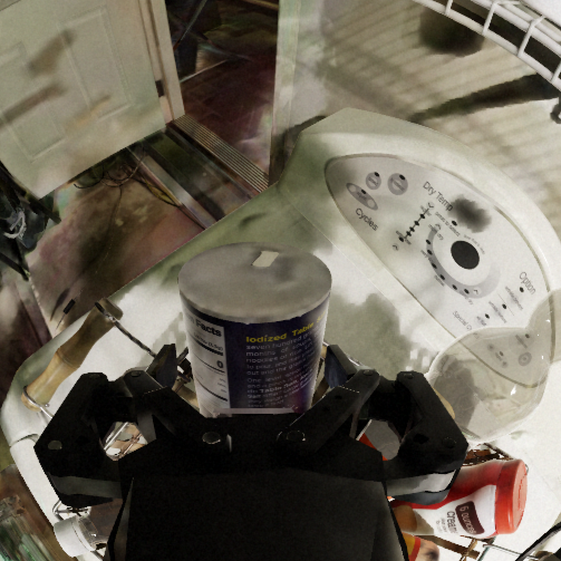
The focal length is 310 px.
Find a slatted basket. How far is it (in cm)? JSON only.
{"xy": [73, 359], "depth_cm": 18.3}
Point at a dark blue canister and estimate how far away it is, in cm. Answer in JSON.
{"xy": [241, 329], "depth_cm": 13.7}
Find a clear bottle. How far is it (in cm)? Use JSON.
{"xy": [505, 394], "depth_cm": 11.0}
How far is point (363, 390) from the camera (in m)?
0.110
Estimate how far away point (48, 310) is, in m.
1.258
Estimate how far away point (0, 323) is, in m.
1.214
